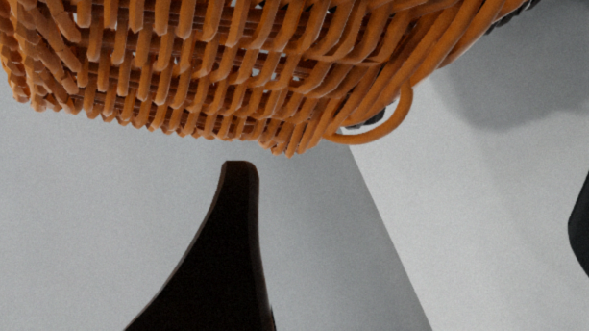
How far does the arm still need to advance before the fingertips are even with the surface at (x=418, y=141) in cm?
About 15.5 cm
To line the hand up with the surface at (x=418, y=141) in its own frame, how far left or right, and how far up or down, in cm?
6.6 cm right and 8.2 cm down
